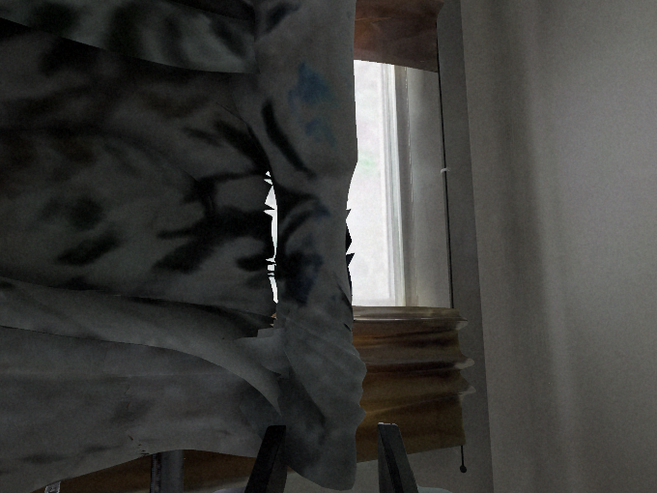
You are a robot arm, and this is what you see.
1. Depth of the spot at (573, 339) from the viewer? Reply in plain English.
That's 1.08 metres.
2. Tell me how far into the scene the spot at (157, 253) sits, measured from the camera. Reply in plain English.
The camera is 0.12 metres from the spot at (157, 253).
3. Find the depth of the spot at (623, 207). Reply in plain English.
Estimated at 0.92 metres.
